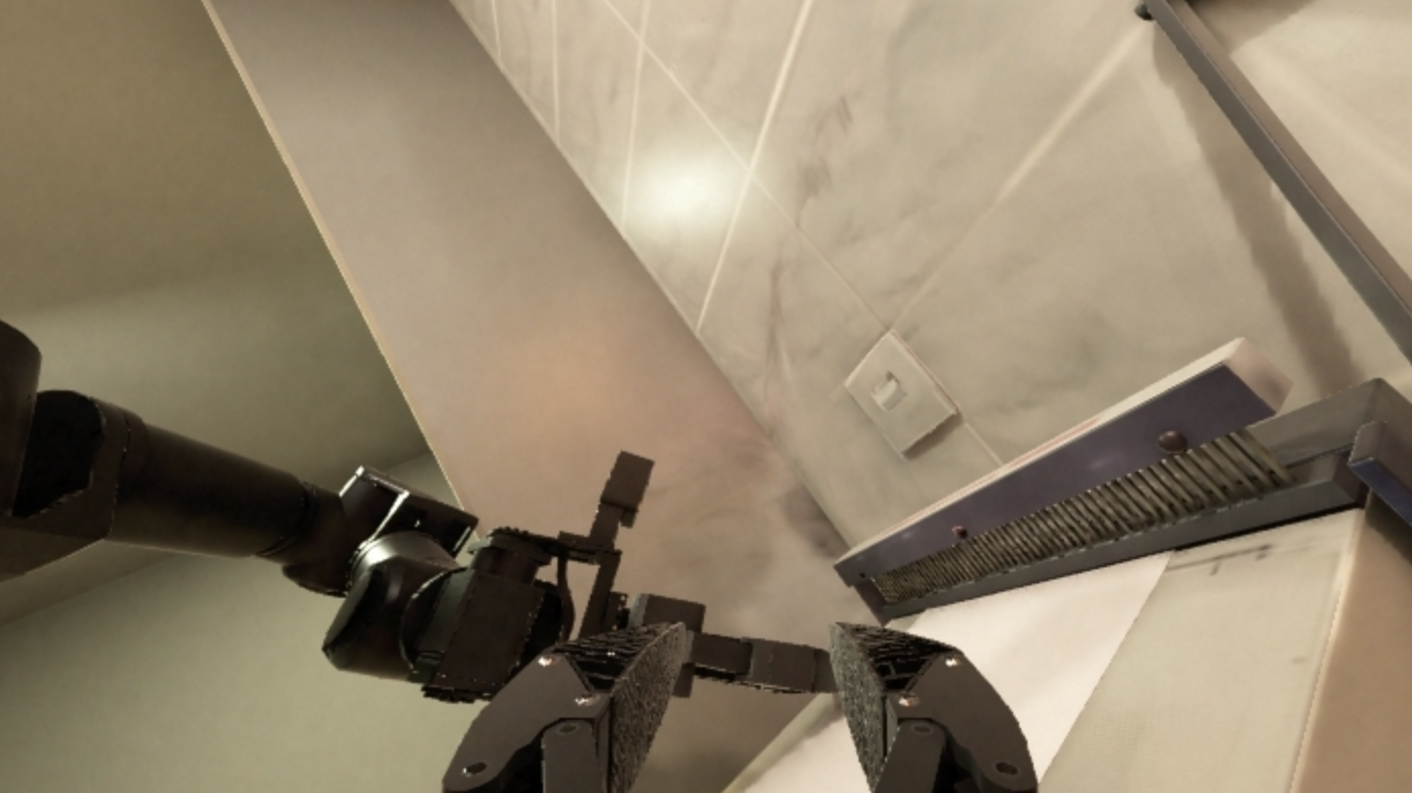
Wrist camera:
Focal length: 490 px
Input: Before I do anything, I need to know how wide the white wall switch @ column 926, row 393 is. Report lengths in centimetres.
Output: The breadth of the white wall switch @ column 926, row 393 is about 11.6 centimeters.
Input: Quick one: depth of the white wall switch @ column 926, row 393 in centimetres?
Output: Relative to the camera, the white wall switch @ column 926, row 393 sits at a depth of 54.9 centimeters.
